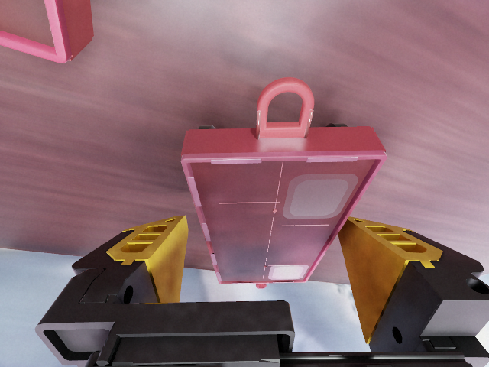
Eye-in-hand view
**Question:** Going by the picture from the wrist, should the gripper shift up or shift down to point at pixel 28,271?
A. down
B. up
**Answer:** A

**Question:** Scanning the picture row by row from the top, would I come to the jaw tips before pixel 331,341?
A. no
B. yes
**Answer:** B

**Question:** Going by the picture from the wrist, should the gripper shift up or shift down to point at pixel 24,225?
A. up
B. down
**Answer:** B

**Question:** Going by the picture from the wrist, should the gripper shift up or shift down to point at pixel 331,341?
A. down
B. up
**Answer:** A

